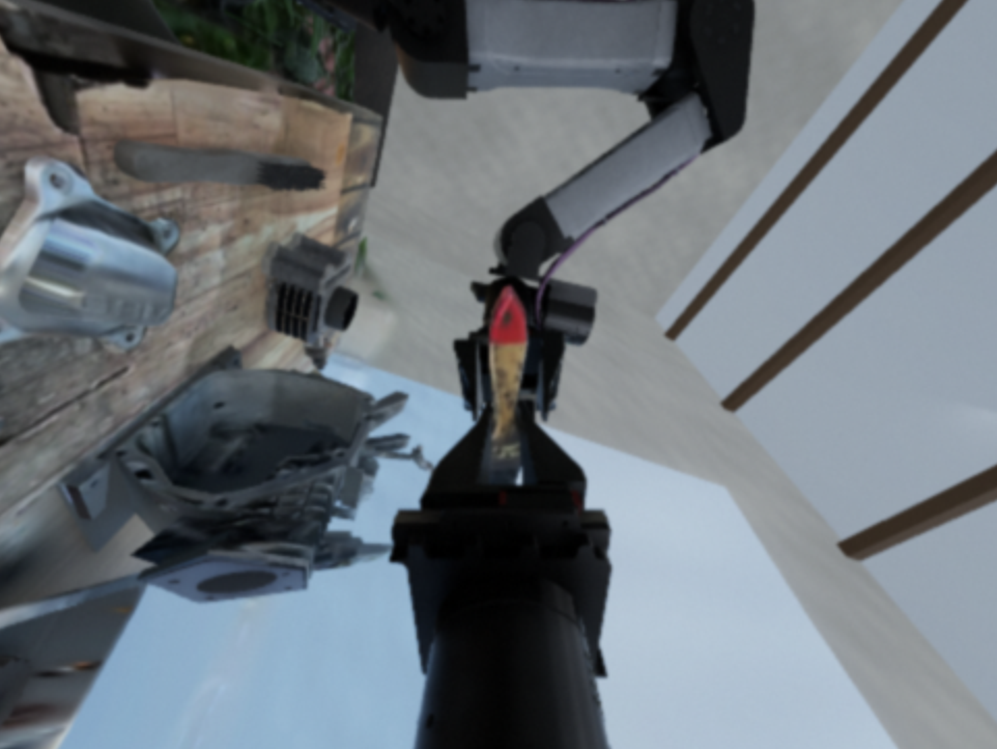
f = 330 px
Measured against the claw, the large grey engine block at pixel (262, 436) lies left.
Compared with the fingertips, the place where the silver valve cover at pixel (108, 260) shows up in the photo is higher.
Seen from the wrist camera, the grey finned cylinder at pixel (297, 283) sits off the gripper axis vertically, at 6 centimeters up.
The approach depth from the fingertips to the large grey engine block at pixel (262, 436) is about 17 centimeters.
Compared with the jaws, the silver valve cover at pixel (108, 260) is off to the left.
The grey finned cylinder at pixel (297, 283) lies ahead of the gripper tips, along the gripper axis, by 23 centimeters.
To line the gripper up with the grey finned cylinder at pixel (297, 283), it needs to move 25 centimeters to the left.
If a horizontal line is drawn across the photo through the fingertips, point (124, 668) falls below it.
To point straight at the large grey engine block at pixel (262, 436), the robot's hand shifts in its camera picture down.
